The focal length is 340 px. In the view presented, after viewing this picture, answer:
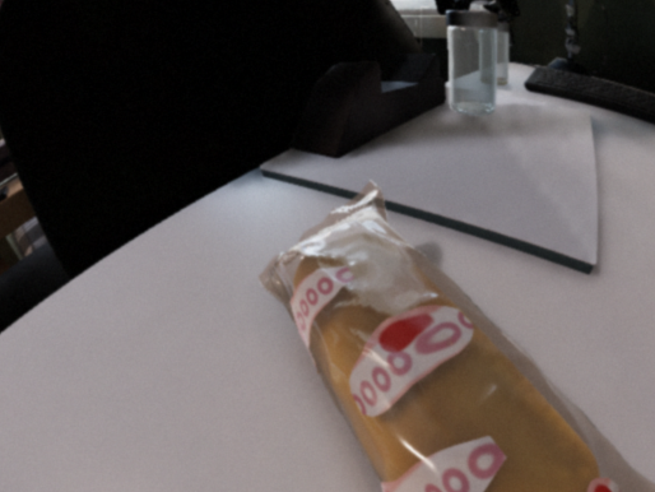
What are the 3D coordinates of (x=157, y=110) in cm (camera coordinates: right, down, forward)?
(-11.2, -9.0, 19.3)

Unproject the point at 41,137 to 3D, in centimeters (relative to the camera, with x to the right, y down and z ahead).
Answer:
(-18.7, -7.1, 15.8)

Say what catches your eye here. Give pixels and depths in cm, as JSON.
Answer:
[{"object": "glass jar", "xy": [468, 83], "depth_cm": 23.9}, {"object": "black keyboard", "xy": [651, 115], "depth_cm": 25.3}, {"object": "wrapped cake", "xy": [521, 467], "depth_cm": 3.8}, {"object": "black holder", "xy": [326, 121], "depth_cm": 21.1}]

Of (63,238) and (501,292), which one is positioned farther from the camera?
(63,238)

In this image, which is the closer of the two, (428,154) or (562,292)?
(562,292)

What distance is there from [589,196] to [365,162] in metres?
0.13

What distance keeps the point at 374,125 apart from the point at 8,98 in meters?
0.26

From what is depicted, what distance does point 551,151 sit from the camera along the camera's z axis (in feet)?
0.63

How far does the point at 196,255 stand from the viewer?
6.06 inches

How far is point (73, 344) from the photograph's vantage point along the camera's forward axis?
11.3 cm

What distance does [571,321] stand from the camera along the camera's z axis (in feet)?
0.31

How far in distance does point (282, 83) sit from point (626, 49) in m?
0.79

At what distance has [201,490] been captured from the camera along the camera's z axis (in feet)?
0.23

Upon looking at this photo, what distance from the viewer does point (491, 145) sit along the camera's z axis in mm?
203

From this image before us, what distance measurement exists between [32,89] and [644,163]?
1.481 ft

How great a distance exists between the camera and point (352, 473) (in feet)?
0.23

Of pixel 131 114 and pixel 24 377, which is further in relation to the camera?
pixel 131 114

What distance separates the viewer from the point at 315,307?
0.247ft
